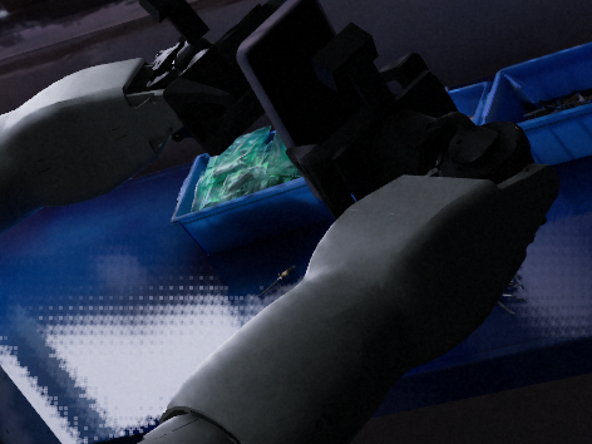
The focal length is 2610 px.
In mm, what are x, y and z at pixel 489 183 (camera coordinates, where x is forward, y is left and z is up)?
(1763, -131, 26)

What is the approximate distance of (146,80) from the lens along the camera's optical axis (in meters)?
2.258

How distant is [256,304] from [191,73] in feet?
0.841

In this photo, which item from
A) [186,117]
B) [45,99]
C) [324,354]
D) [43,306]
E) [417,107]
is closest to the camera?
[324,354]

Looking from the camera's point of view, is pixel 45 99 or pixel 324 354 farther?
pixel 45 99

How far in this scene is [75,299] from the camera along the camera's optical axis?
2419mm

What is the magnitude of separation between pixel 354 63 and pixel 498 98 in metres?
0.360

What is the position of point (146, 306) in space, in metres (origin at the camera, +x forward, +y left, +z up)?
(2.342, 0.135, -0.076)

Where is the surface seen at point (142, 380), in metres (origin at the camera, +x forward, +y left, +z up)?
(2.250, 0.133, -0.137)

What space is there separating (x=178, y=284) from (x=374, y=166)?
18.33 inches

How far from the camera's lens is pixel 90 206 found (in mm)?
2543

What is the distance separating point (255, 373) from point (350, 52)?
32.2 cm

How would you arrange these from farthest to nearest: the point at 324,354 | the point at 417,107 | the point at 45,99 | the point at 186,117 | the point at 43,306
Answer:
the point at 43,306 > the point at 45,99 > the point at 186,117 > the point at 417,107 > the point at 324,354

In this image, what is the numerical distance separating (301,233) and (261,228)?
0.040 m

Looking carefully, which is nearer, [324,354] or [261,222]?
[324,354]

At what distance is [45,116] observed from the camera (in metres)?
2.197

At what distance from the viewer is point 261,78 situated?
6.392ft

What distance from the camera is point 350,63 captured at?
1874 mm

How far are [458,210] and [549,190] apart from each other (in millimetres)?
93

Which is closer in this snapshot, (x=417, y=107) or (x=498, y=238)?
(x=498, y=238)

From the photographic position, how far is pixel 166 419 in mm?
1674

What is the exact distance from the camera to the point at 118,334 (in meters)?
2.331

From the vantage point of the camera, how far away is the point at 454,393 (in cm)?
204.9
